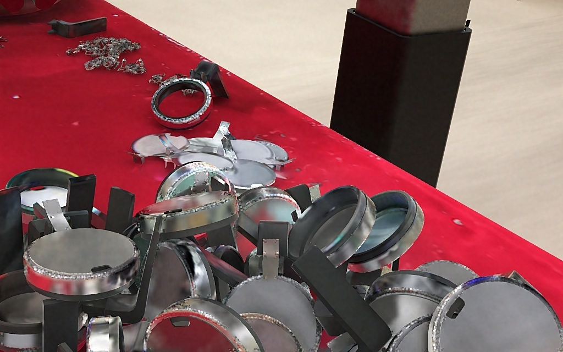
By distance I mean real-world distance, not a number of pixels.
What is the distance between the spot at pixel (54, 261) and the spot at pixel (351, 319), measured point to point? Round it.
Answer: approximately 7 inches
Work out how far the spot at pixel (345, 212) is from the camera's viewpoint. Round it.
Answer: approximately 22 inches
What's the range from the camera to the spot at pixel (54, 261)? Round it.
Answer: approximately 18 inches
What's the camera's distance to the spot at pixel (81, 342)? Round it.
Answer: approximately 20 inches
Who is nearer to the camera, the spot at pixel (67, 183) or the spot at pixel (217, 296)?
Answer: the spot at pixel (217, 296)
